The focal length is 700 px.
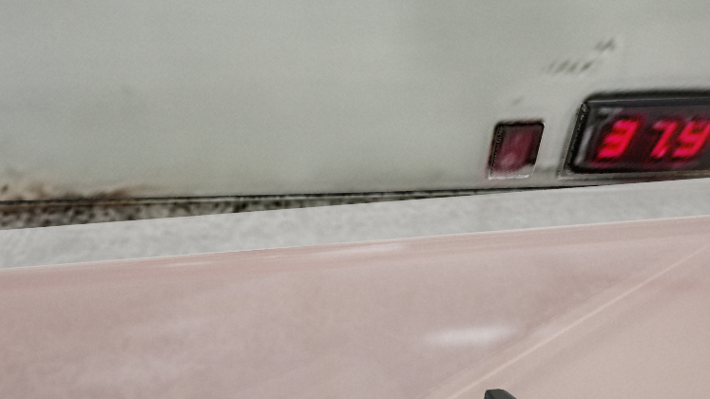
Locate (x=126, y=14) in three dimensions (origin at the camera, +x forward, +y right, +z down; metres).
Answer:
(0.198, -0.065, -0.052)

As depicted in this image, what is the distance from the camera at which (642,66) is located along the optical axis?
214 mm

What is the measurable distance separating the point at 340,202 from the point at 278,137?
39 mm

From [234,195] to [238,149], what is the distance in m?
0.02

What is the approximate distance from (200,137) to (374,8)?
0.07m

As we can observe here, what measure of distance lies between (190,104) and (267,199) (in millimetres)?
52

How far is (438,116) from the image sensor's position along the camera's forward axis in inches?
8.97

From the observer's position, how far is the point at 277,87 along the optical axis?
0.716 ft

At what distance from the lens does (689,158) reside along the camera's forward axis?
0.782 ft

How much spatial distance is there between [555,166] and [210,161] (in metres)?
0.12

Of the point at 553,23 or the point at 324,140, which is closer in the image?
the point at 553,23

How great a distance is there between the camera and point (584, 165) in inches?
9.48

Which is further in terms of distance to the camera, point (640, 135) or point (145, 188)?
point (145, 188)

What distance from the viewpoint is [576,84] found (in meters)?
0.22

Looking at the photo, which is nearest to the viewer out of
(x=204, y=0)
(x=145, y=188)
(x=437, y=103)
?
(x=204, y=0)

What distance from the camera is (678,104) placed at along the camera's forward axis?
0.727 ft

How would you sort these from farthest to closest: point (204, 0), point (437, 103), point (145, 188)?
point (145, 188), point (437, 103), point (204, 0)

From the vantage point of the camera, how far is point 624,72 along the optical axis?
0.21m

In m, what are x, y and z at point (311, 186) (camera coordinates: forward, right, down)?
(0.252, -0.016, -0.005)

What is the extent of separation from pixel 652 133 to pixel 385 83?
0.296 feet

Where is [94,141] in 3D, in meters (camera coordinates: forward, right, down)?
(0.234, -0.087, -0.020)

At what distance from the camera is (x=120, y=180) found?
248mm
